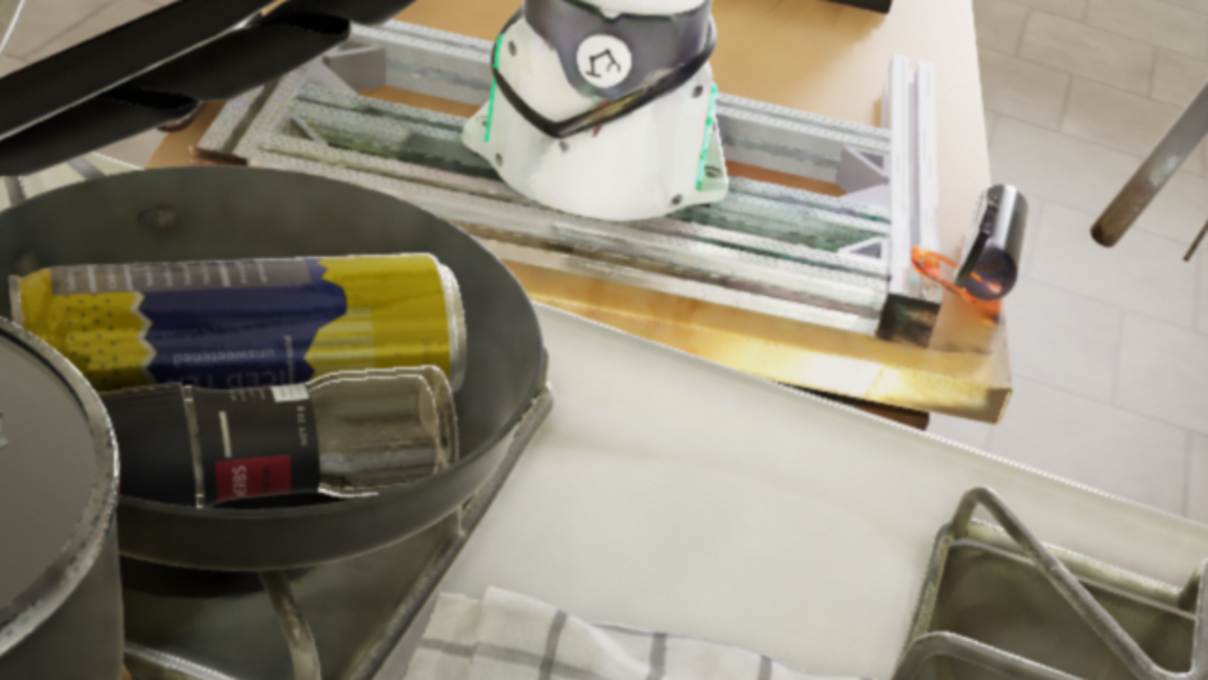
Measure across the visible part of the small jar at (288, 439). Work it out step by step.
Physical size ≈ 8.5 cm
Opposite edges: (191, 449), (456, 423)
Size in the image = √((456 - 191)² + (449 - 423)²) = 266 px
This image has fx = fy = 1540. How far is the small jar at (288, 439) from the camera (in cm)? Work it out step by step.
Distance from the camera = focal length × physical size / size in the image = 1540 × 8.5 / 266 = 49.2 cm
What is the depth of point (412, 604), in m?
0.564
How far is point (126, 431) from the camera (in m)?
0.489
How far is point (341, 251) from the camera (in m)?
0.625
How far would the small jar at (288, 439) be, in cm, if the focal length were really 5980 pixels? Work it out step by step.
Distance from the camera = focal length × physical size / size in the image = 5980 × 8.5 / 266 = 191.1 cm
